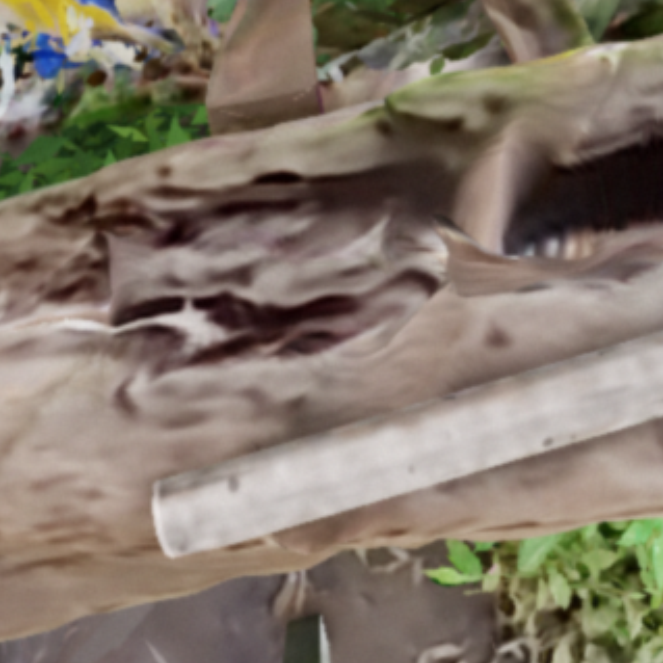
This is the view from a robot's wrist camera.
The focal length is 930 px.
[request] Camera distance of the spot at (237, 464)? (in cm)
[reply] 32.4 cm
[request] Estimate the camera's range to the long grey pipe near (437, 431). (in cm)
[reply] 32.0 cm
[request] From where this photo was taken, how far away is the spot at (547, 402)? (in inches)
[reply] 12.6 in
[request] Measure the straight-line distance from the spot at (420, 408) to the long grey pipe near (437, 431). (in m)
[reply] 0.011 m
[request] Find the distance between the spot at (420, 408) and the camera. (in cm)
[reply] 32.7 cm
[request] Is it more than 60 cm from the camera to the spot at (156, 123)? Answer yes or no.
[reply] yes
